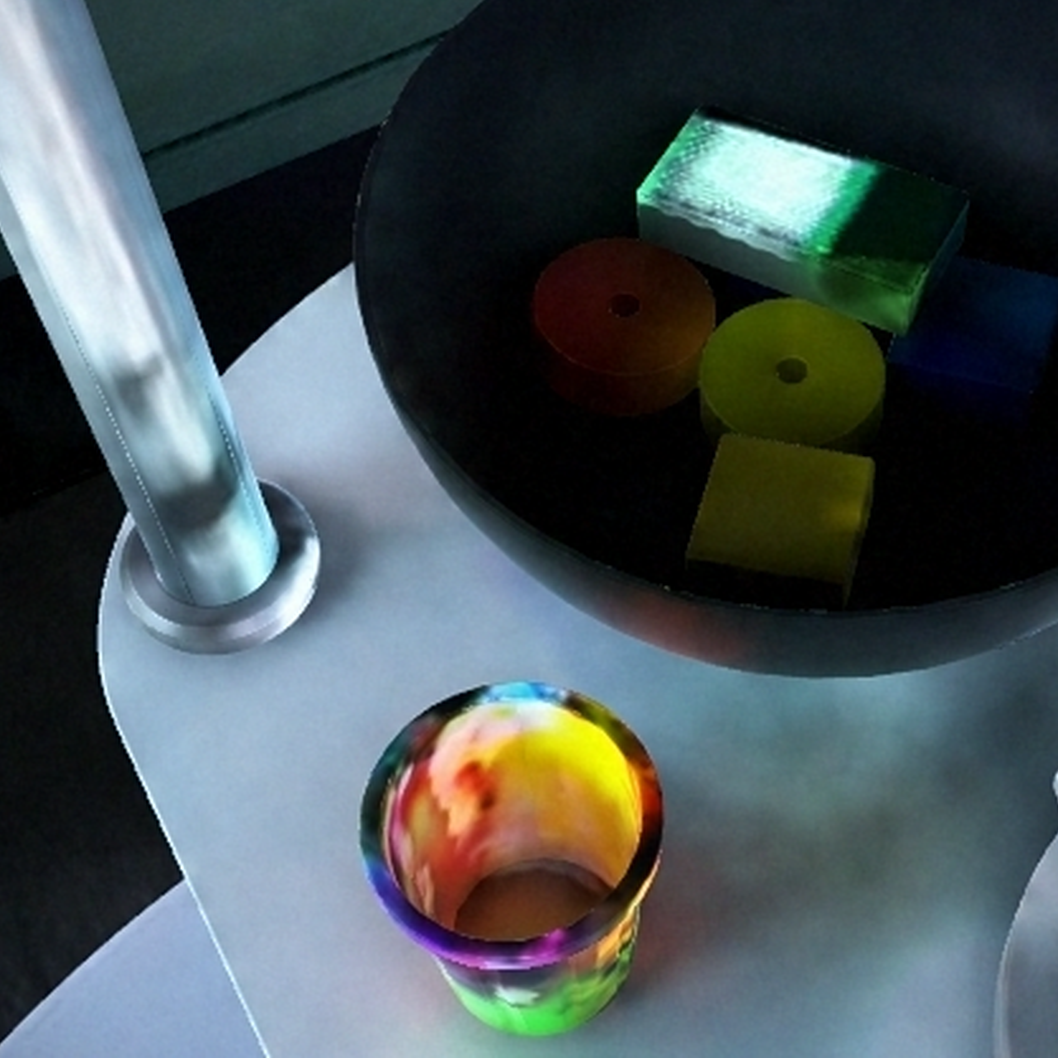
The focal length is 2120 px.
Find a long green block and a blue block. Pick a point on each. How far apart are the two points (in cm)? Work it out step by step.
Long green block: at (879, 260), depth ≈ 41.2 cm
Blue block: at (983, 310), depth ≈ 42.3 cm
Gap in the image plane ≈ 2.4 cm
Depth gap = 42.3 - 41.2 = 1.1 cm
Straight-line distance = sqrt(gap in the image plane^2 + depth gap^2) = sqrt(2.4^2 + 1.1^2) = 2.6 cm
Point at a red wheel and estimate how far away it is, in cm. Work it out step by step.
Position in the image: (605, 303)
Edges: (530, 327), (712, 327)
Size in pixels = 712 - 530 = 182 px
Actual size ≈ 3.6 cm
Depth = focal length * actual size / size in pixels = 2120 * 3.6 / 182 = 41.9 cm
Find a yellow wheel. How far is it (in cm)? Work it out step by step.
Position in the image: (823, 402)
Edges: (698, 372), (885, 378)
Size in pixels = sqrt((885 - 698)^2 + (378 - 372)^2) = 187 px
Actual size ≈ 3.7 cm
Depth = focal length * actual size / size in pixels = 2120 * 3.7 / 187 = 41.9 cm
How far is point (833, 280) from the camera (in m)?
0.41
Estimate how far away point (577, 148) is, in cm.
44.8
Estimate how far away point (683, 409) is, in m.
0.43
